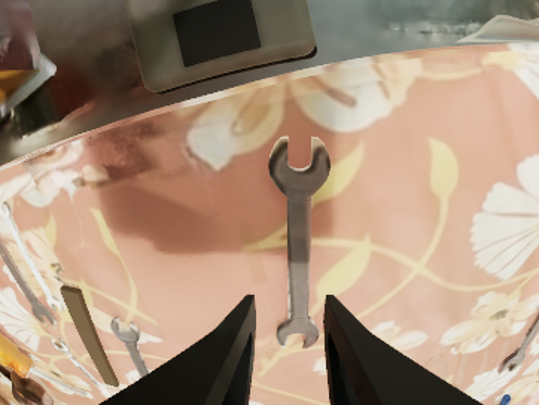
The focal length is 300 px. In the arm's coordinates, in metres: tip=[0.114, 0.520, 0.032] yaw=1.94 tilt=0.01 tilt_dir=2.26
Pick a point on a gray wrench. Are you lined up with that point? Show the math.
Gray wrench: at (316, 173)
Spot straight below the gripper: (289, 259)
Offset right in the picture ≈ 0.010 m
Offset up in the picture ≈ 0.043 m
Picture right, in the arm's axes = (cos(yaw), sin(yaw)) = (cos(1.94), sin(1.94)) = (-0.361, 0.933)
Picture up, in the arm's axes = (-sin(yaw), cos(yaw)) = (-0.933, -0.361)
Move = offset right × picture right + offset up × picture up = 0.010 × (-0.361, 0.933) + 0.043 × (-0.933, -0.361) = (-0.044, -0.006) m
New position = tip + move = (0.114, 0.520) + (-0.044, -0.006) = (0.070, 0.514) m
Distance to move = √((-0.044)² + (-0.006)²) = 0.044 m
Lined up (within 0.02 m)? 0.044 ≥ 0.02, so no
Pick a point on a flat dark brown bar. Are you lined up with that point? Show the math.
Flat dark brown bar: at (90, 341)
Spot straight below the gripper: (289, 259)
Offset right in the picture ≈ -0.145 m
Offset up in the picture ≈ -0.080 m
Picture right, in the arm's axes = (cos(yaw), sin(yaw)) = (cos(1.94), sin(1.94)) = (-0.361, 0.933)
Picture up, in the arm's axes = (-sin(yaw), cos(yaw)) = (-0.933, -0.361)
Move = offset right × picture right + offset up × picture up = -0.145 × (-0.361, 0.933) + (-0.080) × (-0.933, -0.361) = (0.127, -0.106) m
New position = tip + move = (0.114, 0.520) + (0.127, -0.106) = (0.241, 0.414) m
Distance to move = √(0.127² + (-0.106)²) = 0.165 m
Lined up (within 0.02 m)? 0.165 ≥ 0.02, so no
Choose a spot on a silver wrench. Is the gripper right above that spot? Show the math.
Silver wrench: at (42, 283)
Spot straight below the gripper: (289, 259)
Offset right in the picture ≈ -0.170 m
Offset up in the picture ≈ -0.031 m
Picture right, in the arm's axes = (cos(yaw), sin(yaw)) = (cos(1.94), sin(1.94)) = (-0.361, 0.933)
Picture up, in the arm's axes = (-sin(yaw), cos(yaw)) = (-0.933, -0.361)
Move = offset right × picture right + offset up × picture up = -0.170 × (-0.361, 0.933) + (-0.031) × (-0.933, -0.361) = (0.090, -0.147) m
New position = tip + move = (0.114, 0.520) + (0.090, -0.147) = (0.204, 0.373) m
Distance to move = √(0.090² + (-0.147)²) = 0.172 m
Lined up (within 0.02 m)? 0.172 ≥ 0.02, so no
